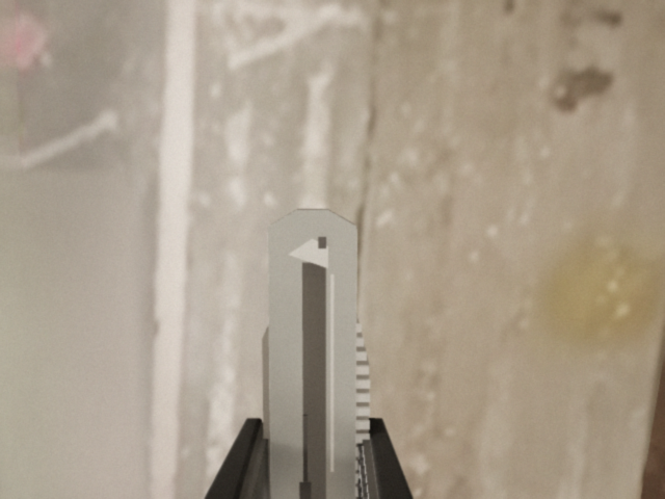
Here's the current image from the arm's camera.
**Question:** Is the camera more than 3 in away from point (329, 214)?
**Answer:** Yes

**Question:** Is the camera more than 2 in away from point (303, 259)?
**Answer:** Yes

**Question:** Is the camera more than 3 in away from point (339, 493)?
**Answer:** Yes

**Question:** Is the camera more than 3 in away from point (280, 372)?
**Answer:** Yes

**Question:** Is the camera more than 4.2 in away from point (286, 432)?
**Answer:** Yes

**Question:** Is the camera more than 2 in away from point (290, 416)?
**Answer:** Yes

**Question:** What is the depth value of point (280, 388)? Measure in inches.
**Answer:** 5.9 in

